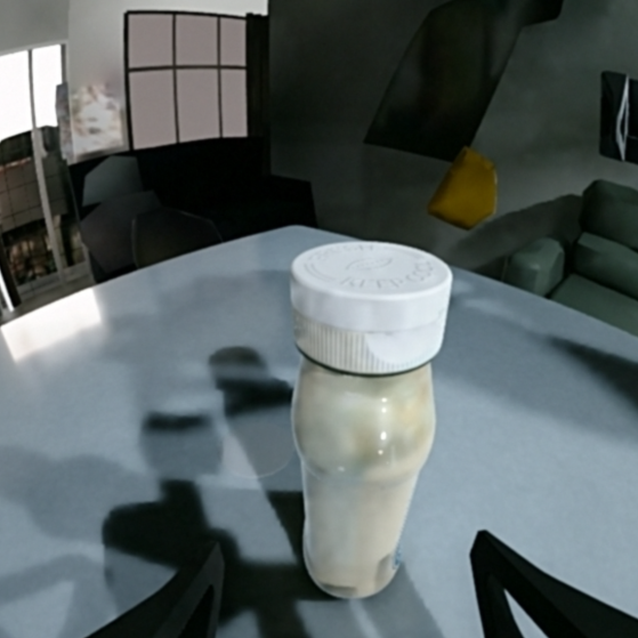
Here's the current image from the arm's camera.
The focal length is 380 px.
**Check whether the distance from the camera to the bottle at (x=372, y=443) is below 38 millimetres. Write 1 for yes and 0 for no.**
0

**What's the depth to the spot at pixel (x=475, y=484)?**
185 millimetres or so.

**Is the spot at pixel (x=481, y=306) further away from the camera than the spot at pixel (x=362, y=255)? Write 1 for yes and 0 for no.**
1

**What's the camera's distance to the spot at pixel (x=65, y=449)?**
The spot at pixel (x=65, y=449) sits about 208 millimetres away.

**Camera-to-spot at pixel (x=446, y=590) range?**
131 millimetres.

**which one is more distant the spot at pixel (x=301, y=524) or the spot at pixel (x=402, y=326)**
Probably the spot at pixel (x=301, y=524).

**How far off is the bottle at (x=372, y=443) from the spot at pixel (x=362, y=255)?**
It's about 49 millimetres.

